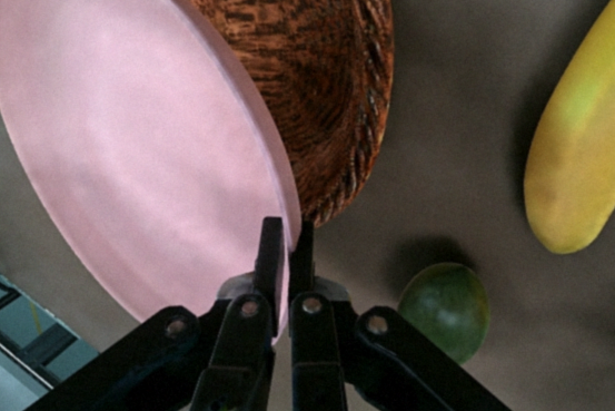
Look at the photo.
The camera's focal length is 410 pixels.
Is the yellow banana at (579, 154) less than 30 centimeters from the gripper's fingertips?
Yes.
